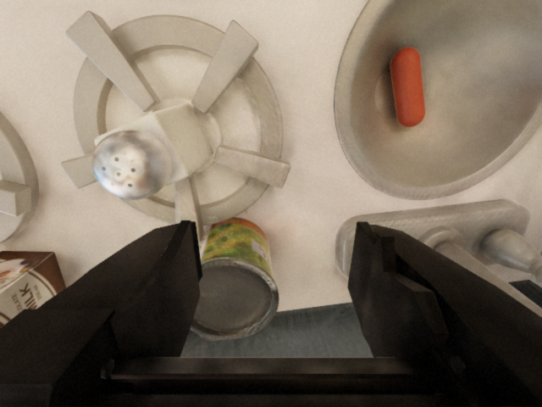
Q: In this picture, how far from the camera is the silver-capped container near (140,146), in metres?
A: roughly 0.084m
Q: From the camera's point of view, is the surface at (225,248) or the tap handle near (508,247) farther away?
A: the tap handle near (508,247)
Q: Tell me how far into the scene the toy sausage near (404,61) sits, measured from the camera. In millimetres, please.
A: roughly 189mm
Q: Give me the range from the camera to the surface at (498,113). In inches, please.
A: roughly 7.7in
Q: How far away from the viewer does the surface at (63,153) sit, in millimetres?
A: roughly 162mm
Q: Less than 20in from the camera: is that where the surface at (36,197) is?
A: yes
